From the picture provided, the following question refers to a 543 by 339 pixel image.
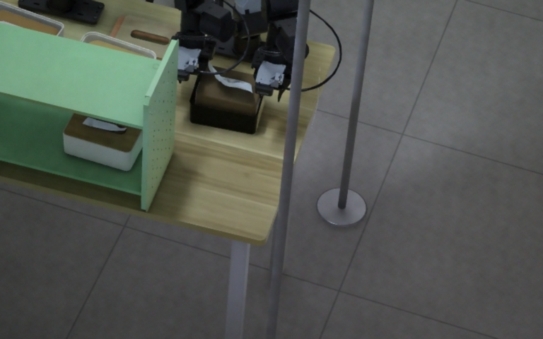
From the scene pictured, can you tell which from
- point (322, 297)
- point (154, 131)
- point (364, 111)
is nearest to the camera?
point (154, 131)

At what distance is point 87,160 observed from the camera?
4.353m

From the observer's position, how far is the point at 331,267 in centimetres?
523.4

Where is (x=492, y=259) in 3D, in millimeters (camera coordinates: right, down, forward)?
(588, 240, 5286)

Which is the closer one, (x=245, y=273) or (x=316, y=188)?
(x=245, y=273)

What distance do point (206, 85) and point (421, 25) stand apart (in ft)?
4.997

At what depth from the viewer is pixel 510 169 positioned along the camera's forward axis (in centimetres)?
550.6

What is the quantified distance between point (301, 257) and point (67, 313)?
639 millimetres

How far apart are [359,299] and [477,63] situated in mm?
962

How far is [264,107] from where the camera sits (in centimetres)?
458.4

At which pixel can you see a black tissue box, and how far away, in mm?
(252, 121), 4489 mm

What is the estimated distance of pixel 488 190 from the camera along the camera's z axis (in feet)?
17.881

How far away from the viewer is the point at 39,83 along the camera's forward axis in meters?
4.209

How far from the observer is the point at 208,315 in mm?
5103

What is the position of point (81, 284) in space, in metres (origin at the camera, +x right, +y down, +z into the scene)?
(-0.491, 0.299, 5.144)

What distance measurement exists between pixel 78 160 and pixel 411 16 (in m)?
1.806

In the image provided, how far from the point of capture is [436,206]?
212.55 inches
